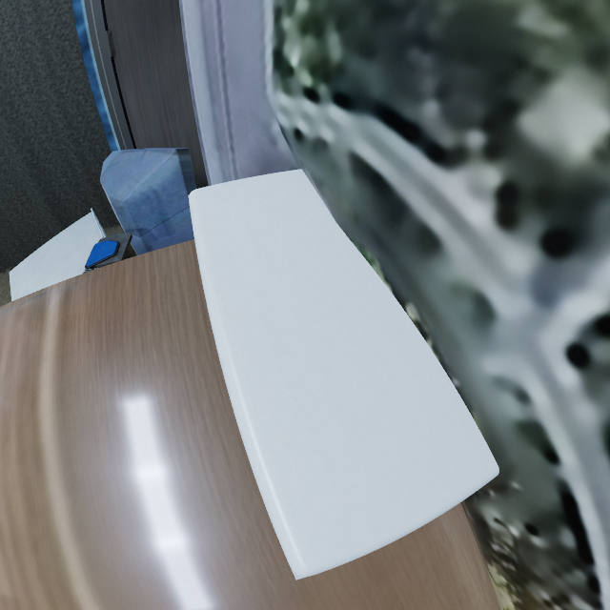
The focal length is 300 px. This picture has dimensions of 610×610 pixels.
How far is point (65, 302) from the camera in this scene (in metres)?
0.131

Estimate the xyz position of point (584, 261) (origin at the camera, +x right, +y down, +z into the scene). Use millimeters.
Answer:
(45, -7, 33)

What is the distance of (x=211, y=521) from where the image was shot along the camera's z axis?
0.290ft

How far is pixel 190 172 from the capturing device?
1010 millimetres

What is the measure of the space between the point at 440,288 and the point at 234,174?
6.40 inches

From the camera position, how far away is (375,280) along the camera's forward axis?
9.5 centimetres

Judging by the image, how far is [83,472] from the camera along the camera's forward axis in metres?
0.089

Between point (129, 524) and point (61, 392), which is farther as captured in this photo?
point (61, 392)

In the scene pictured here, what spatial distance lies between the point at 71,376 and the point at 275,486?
117mm

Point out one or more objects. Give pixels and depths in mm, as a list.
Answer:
- white box (344, 392): 75 mm

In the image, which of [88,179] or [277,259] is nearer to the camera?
[277,259]

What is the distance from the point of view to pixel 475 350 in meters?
0.065

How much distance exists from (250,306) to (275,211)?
0.043m

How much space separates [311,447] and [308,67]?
0.112 meters

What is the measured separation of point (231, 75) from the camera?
12.1 cm

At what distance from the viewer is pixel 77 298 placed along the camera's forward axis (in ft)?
0.437

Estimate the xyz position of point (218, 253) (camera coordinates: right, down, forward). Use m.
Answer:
(-0.029, -0.017, 0.096)

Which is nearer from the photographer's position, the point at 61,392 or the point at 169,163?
the point at 61,392
